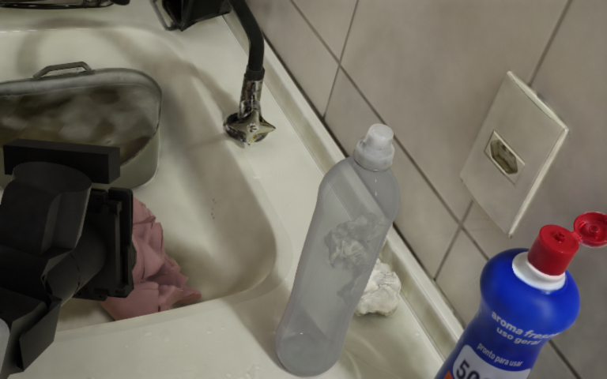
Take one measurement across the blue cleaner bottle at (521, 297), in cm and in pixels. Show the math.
True size ≈ 6.7 cm
Edge pixels: (479, 278), (575, 321)
Apparent size = sqrt((575 - 479)^2 + (321 - 278)^2) = 105 px
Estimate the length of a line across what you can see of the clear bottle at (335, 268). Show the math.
True size ≈ 5.7 cm
Edge pixels: (300, 257), (369, 280)
Apparent size = sqrt((369 - 300)^2 + (280 - 257)^2) = 73 px
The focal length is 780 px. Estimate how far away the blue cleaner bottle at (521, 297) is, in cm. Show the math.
Distance from the camera = focal length * true size / apparent size = 780 * 6.7 / 105 = 49.8 cm
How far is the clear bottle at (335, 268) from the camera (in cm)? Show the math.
Distance from the camera = focal length * true size / apparent size = 780 * 5.7 / 73 = 60.9 cm
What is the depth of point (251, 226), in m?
0.852
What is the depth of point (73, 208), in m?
0.576
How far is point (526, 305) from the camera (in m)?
0.511
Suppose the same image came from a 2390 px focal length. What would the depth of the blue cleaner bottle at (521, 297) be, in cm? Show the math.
Distance from the camera = focal length * true size / apparent size = 2390 * 6.7 / 105 = 152.5 cm
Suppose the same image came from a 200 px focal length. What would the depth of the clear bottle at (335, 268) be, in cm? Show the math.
Distance from the camera = focal length * true size / apparent size = 200 * 5.7 / 73 = 15.6 cm
